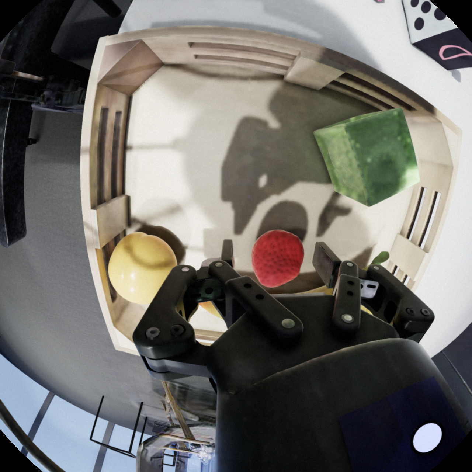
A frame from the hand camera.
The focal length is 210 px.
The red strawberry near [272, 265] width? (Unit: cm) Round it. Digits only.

4

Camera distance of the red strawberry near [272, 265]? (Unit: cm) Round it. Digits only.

14

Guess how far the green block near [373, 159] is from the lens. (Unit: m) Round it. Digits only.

0.11

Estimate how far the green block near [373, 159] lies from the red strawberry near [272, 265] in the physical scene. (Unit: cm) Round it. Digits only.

10

